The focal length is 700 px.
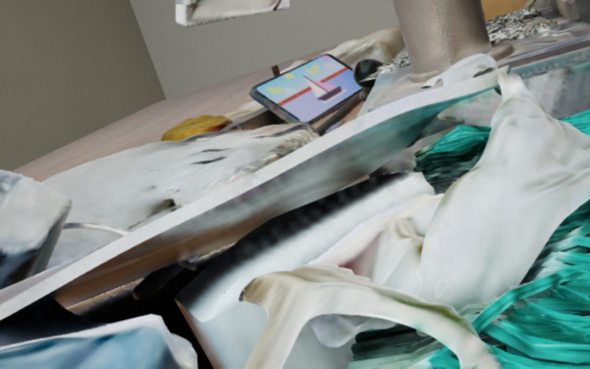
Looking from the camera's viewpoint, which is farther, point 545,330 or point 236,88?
point 236,88

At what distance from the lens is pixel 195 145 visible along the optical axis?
0.652m

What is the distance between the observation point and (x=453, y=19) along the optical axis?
35.8 cm

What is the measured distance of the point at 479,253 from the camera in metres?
0.164

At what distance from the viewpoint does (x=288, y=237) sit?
0.719ft

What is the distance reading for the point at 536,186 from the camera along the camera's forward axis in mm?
172

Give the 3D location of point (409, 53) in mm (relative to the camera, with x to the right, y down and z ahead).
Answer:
(63, -72, 381)

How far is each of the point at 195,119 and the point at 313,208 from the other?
79.7cm

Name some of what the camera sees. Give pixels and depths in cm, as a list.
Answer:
- white plastic bag (415, 278): 16.6 cm

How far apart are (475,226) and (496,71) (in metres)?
0.071

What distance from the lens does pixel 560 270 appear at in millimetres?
161

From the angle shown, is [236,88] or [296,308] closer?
[296,308]

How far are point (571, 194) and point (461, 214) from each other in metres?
0.027

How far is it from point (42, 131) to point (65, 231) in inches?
73.85

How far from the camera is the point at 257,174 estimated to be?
7.59 inches

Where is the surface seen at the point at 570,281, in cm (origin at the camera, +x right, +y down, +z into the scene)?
(6.3, 2.2, 15.8)

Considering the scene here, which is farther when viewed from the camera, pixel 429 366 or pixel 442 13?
pixel 442 13

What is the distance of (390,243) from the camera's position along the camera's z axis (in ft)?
0.626
